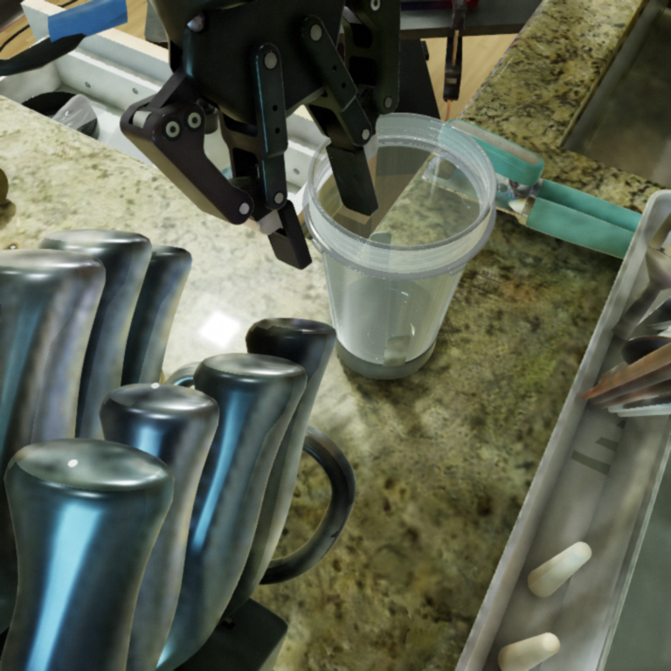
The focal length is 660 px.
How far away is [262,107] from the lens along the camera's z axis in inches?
10.33

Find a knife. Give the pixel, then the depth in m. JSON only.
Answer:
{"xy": [79, 617], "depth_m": 0.107}

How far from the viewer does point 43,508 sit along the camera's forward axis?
10.1cm

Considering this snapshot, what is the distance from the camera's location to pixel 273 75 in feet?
0.850

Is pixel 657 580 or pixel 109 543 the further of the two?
pixel 657 580

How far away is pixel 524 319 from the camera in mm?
485

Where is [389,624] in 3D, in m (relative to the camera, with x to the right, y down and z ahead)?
(0.031, 0.165, 0.376)

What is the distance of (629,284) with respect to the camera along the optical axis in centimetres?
43.1

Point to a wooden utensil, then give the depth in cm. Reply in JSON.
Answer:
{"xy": [655, 360], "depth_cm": 23.2}

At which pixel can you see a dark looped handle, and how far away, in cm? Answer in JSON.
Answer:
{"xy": [323, 452], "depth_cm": 23.6}

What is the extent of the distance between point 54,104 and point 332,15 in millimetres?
621

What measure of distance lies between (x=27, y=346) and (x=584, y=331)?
0.422m

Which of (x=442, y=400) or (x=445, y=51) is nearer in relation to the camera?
(x=442, y=400)

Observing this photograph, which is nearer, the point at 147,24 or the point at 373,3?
the point at 373,3

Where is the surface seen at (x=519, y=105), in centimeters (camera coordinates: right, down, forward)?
(17.0, -21.3, 60.8)

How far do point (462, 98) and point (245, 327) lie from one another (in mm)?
1629

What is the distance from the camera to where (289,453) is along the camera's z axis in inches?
7.37

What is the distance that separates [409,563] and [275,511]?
22.5 cm

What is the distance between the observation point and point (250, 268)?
51.0cm

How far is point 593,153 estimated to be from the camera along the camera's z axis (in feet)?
2.605
